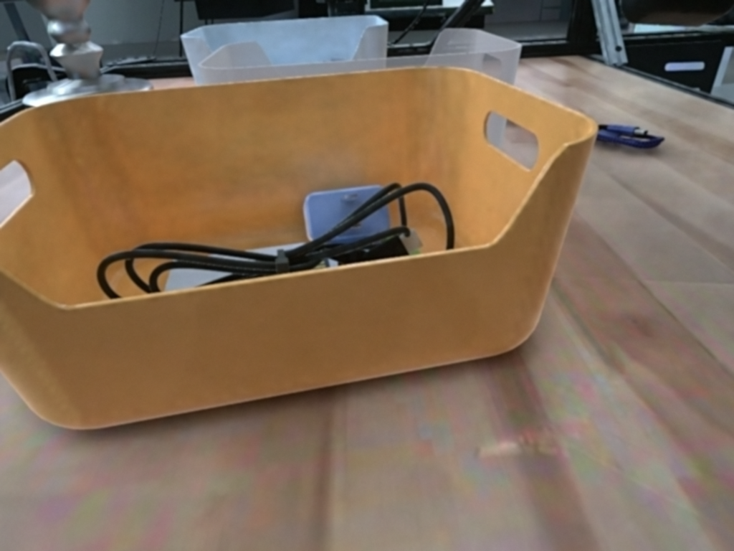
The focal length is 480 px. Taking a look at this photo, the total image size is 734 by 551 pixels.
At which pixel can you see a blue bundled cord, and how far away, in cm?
[605, 132], 38.0 cm

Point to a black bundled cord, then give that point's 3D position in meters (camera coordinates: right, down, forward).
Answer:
[253, 270], at (-0.043, -0.002, 0.181)

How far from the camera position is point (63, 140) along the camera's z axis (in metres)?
0.211

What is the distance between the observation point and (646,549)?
118mm

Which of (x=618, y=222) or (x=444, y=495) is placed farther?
(x=618, y=222)

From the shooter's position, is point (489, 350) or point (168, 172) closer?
point (489, 350)

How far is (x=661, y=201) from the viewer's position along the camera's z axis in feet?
0.939

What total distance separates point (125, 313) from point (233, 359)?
0.107ft

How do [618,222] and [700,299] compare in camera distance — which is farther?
[618,222]

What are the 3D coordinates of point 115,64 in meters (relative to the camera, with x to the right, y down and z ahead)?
(-0.392, -0.329, 0.746)

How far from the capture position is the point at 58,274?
0.191 meters

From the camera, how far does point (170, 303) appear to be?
12.7 cm

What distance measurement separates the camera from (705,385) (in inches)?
6.40

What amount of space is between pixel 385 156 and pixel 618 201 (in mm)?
148

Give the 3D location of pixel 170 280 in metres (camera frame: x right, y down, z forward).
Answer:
(-0.086, 0.002, 0.208)

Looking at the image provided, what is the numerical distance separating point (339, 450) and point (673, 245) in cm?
20.2

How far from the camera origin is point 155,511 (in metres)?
0.133

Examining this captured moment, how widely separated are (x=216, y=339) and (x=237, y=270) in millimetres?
46

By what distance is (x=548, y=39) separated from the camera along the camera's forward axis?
78.5 centimetres
